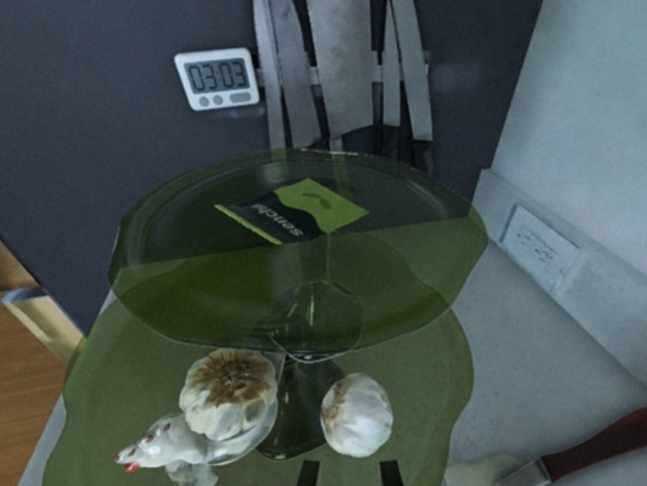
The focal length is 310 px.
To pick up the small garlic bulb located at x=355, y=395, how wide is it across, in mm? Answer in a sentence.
That'd be about 43 mm.
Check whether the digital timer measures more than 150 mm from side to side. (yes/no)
no
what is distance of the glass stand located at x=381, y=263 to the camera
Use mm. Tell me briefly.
Roughly 162 mm from the viewpoint.
